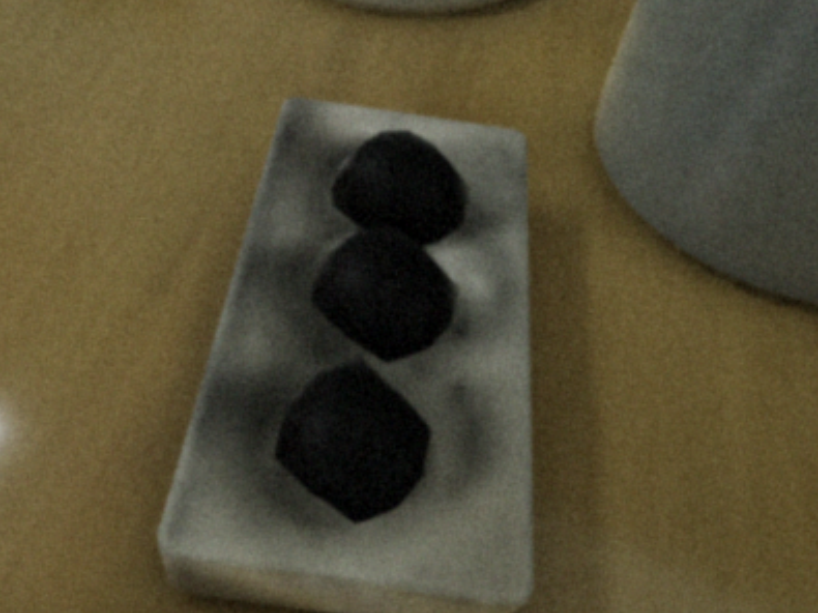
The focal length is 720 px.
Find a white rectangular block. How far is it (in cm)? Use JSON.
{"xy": [293, 456], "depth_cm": 16.1}
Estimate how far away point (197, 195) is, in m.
0.260
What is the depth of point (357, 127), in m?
0.233
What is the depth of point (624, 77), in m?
0.240
